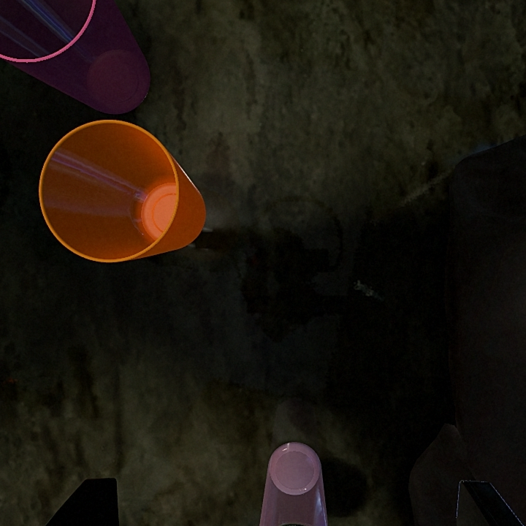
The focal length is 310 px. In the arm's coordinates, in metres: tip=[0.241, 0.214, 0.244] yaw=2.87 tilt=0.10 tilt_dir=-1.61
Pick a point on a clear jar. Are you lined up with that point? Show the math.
Clear jar: pixel (296, 468)
Spot straight below the gripper: (293, 338)
Gap right in the image ≈ 0.002 m
Gap up in the image ≈ -0.083 m
Image right, in the arm's axes = (cos(yaw), sin(yaw)) = (cos(2.87), sin(2.87)) = (-0.963, 0.268)
Image up, in the arm's axes = (-sin(yaw), cos(yaw)) = (-0.268, -0.963)
Move = gap right × image right + gap up × image up = 0.002 × (-0.963, 0.268) + (-0.083) × (-0.268, -0.963) = (0.020, 0.080) m
Goal = tip + move = (0.241, 0.214) + (0.020, 0.080) = (0.261, 0.294) m
Distance to move = √(0.020² + 0.080²) = 0.082 m
Lined up (within 0.02 m)? 0.082 ≥ 0.02, so no
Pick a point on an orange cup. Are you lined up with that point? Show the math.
Orange cup: pixel (152, 201)
Spot straight below the gripper: (293, 338)
Gap right in the image ≈ -0.115 m
Gap up in the image ≈ 0.110 m
Image right, in the arm's axes = (cos(yaw), sin(yaw)) = (cos(2.87), sin(2.87)) = (-0.963, 0.268)
Image up, in the arm's axes = (-sin(yaw), cos(yaw)) = (-0.268, -0.963)
Move = gap right × image right + gap up × image up = -0.115 × (-0.963, 0.268) + 0.110 × (-0.268, -0.963) = (0.081, -0.137) m
Goal = tip + move = (0.241, 0.214) + (0.081, -0.137) = (0.322, 0.077) m
Distance to move = √(0.081² + (-0.137)²) = 0.159 m
Lined up (within 0.02 m)? 0.159 ≥ 0.02, so no
